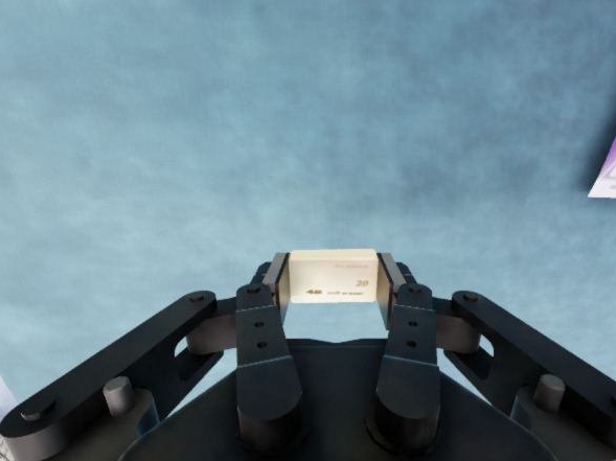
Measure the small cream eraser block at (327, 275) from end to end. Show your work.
Real span ≈ 4.3 cm
Opposite edges: (289, 276), (377, 275)
Span in the image = sqrt((377 - 289)^2 + (276 - 275)^2) = 88 px
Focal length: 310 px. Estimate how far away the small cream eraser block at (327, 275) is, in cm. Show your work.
Distance from the camera = focal length * real span / span in the image = 310 * 4.3 / 88 = 15.1 cm
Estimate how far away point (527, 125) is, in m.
0.209
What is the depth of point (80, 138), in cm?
20.5
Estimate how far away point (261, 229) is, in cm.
23.3
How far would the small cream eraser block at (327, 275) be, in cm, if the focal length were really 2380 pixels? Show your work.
Distance from the camera = focal length * real span / span in the image = 2380 * 4.3 / 88 = 116.3 cm
